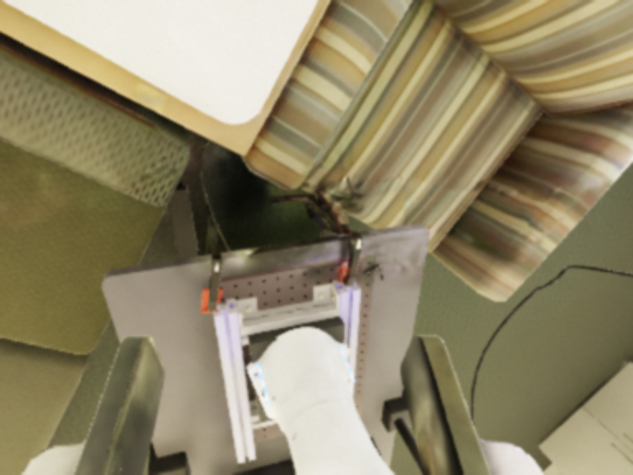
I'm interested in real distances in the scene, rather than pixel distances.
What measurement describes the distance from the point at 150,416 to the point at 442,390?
0.075 m

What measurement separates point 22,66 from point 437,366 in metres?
0.662

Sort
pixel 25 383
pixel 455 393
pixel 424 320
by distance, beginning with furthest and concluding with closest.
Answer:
pixel 424 320 > pixel 25 383 > pixel 455 393

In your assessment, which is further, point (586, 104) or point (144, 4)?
point (586, 104)

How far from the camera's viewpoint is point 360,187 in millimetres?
970

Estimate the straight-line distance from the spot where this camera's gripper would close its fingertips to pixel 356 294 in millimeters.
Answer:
561

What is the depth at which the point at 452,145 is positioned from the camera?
998 mm

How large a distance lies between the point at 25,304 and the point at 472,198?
1.210 metres

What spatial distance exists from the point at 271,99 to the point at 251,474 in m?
0.852

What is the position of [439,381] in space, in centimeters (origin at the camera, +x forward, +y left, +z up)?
(9.3, -2.9, -3.5)

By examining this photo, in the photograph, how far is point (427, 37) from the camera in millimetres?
845

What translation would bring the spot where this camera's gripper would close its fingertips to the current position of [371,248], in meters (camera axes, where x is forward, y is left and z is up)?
(0.582, -0.110, 0.008)

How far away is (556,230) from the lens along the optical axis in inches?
38.64

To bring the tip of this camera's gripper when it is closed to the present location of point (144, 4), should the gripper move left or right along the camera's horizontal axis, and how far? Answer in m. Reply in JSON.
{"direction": "left", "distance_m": 0.213}

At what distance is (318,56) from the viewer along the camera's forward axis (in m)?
0.608

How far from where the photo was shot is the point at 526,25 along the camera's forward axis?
2.490 feet

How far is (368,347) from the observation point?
0.817 metres

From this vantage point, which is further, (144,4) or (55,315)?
(55,315)

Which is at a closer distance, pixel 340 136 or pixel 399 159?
pixel 340 136

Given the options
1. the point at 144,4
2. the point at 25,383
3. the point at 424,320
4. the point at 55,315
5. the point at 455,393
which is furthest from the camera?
the point at 424,320

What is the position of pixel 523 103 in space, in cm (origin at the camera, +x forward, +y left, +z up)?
(101.4, -53.3, 35.0)

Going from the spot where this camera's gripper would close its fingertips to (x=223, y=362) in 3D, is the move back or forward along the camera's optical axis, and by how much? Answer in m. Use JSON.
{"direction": "forward", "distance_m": 0.524}

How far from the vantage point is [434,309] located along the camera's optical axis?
194.5 cm

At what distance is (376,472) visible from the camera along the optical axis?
0.441 m

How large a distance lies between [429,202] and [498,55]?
37.7 centimetres

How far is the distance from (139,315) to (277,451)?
1.721 ft

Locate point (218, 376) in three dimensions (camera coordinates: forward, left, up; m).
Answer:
(0.720, 0.199, -0.280)
